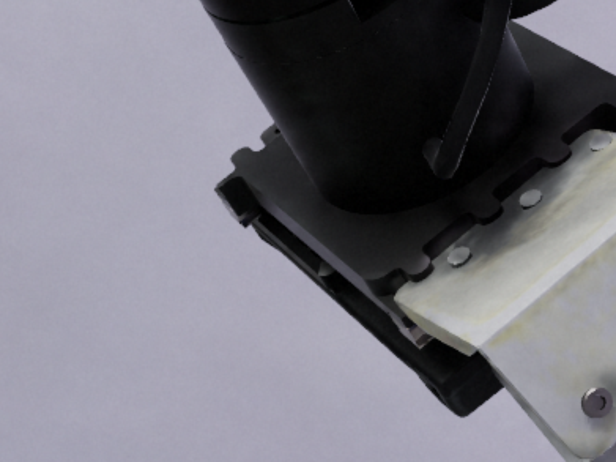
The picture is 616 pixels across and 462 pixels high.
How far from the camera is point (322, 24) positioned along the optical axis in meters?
0.339

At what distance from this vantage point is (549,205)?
0.344m

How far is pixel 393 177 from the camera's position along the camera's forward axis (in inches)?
14.33

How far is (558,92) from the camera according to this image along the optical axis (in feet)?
1.233

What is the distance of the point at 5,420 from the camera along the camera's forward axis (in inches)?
27.33

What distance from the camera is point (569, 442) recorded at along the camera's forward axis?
30.7cm

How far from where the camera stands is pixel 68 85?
689mm

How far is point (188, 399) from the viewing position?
2.258 ft
